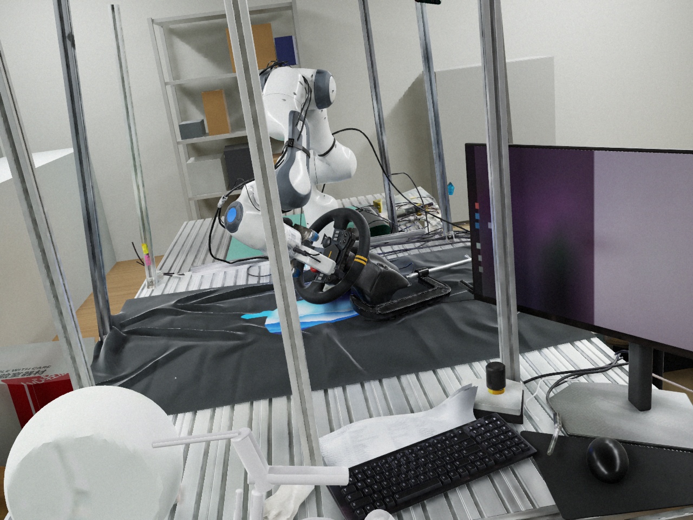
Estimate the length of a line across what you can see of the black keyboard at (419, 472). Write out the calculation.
Actual size ≈ 33.4 cm
Endpoints: (336, 504), (519, 434)
Size in the image = √((519 - 336)² + (504 - 434)²) = 196 px
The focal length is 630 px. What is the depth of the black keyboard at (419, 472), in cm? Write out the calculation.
Depth = focal length · actual size / size in the image = 630 · 33.4 / 196 = 107.4 cm
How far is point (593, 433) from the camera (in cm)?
107.8
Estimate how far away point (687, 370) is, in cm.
257.8
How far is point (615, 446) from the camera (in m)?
0.991
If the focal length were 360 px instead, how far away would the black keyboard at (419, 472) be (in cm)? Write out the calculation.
Depth = focal length · actual size / size in the image = 360 · 33.4 / 196 = 61.3 cm
